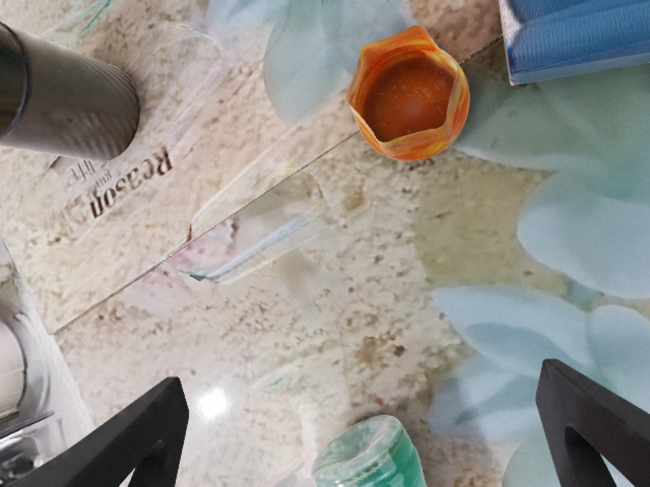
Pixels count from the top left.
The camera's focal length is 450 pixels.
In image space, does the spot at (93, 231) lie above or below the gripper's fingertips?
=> Above
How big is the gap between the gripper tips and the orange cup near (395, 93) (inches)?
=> Approx. 8.9 inches
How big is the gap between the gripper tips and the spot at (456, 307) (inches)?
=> Approx. 7.6 inches
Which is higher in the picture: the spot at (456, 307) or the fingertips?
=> The spot at (456, 307)
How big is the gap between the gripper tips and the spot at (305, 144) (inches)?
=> Approx. 9.1 inches
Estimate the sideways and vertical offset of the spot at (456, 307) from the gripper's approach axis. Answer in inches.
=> Right 2.8 inches, down 3.5 inches
